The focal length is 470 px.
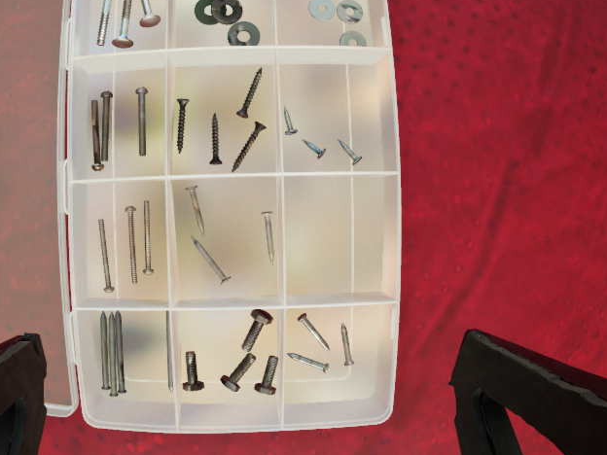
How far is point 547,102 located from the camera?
0.815 feet

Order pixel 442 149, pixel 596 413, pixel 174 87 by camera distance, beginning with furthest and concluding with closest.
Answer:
pixel 442 149 → pixel 174 87 → pixel 596 413

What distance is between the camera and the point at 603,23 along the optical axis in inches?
9.97

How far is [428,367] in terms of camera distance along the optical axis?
245 millimetres

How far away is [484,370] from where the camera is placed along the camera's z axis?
8.6 centimetres

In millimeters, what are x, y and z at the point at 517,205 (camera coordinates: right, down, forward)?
(122, -12, 248)

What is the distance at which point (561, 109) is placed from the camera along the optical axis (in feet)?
0.820

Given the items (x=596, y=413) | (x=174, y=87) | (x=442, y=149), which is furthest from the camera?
(x=442, y=149)

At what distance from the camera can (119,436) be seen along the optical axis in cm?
22.6

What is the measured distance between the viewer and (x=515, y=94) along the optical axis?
9.66 inches

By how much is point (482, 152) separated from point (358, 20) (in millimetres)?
96

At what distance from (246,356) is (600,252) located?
22.4cm

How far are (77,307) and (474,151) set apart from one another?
216 millimetres

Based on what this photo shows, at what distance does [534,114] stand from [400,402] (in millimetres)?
179

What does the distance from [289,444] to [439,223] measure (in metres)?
0.143

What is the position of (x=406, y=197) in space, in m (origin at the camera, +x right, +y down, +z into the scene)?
(0.053, -0.015, 0.239)

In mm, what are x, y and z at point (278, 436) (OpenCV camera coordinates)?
(-11, 112, 237)

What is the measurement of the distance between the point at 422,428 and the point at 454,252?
0.101 meters

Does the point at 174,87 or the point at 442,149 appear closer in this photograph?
the point at 174,87

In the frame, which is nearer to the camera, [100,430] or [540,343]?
[100,430]

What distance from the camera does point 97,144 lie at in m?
0.212

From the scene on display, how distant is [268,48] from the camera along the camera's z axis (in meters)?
0.200

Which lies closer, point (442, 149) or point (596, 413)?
point (596, 413)
